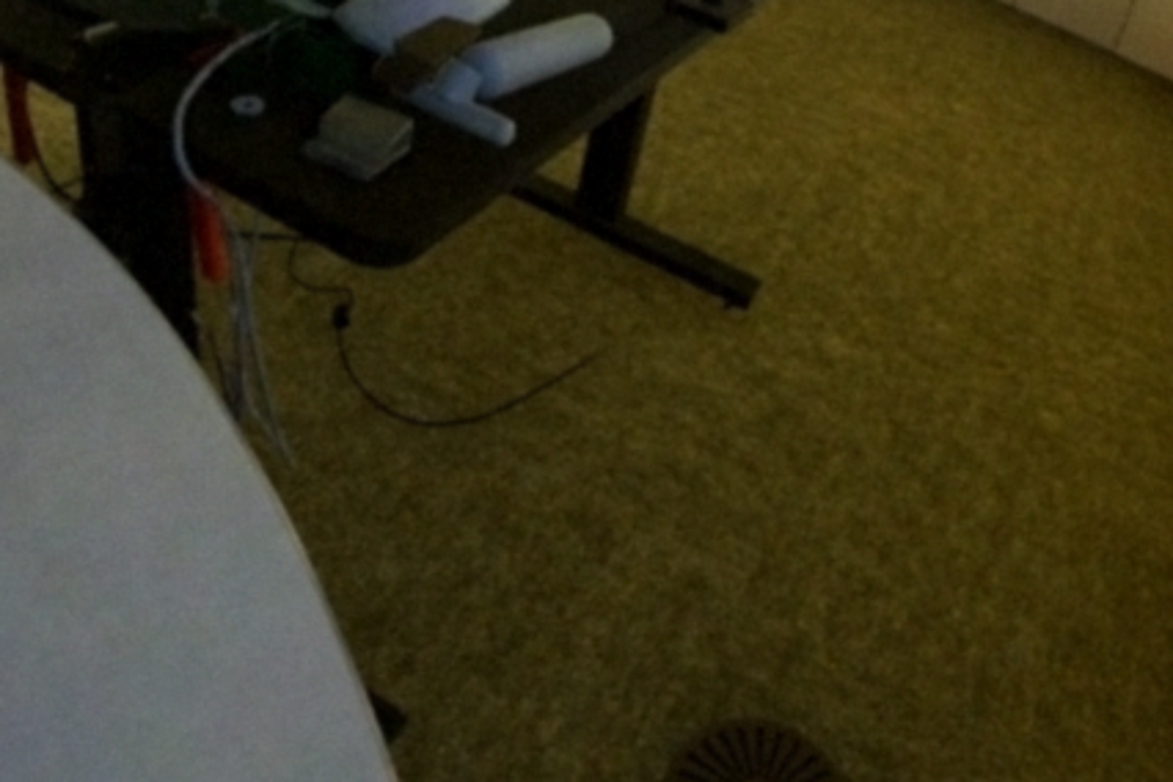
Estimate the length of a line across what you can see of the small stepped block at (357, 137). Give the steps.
Physical size ≈ 4.8 cm
Edges: (319, 121), (401, 156)
Size in the image = sqrt((401 - 319)^2 + (156 - 121)^2) = 89 px
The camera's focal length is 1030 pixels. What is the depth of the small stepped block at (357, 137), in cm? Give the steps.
Depth = focal length * physical size / size in the image = 1030 * 4.8 / 89 = 55.6 cm
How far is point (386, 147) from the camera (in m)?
0.527
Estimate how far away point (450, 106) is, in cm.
57.0
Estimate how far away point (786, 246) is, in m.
1.844
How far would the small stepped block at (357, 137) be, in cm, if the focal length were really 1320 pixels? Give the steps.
Depth = focal length * physical size / size in the image = 1320 * 4.8 / 89 = 71.2 cm
